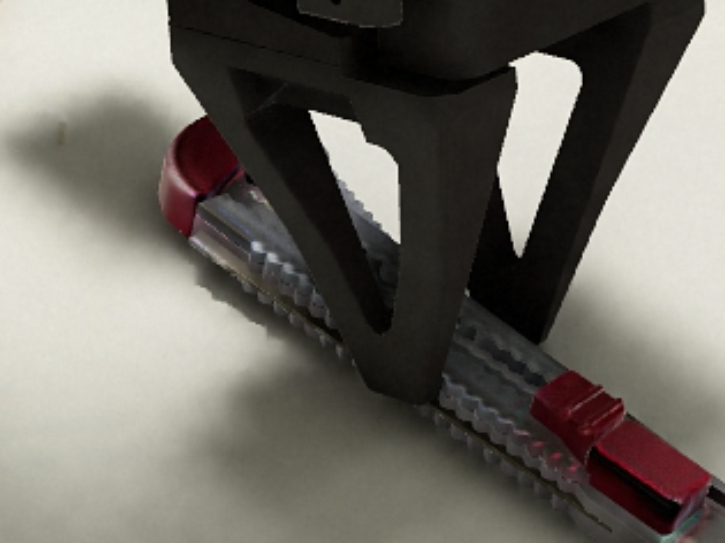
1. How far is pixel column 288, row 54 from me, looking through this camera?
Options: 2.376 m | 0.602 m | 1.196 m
0.602 m
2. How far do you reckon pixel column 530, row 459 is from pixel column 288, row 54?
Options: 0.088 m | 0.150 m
0.088 m
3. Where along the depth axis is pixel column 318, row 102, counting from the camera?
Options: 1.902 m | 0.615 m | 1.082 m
0.615 m
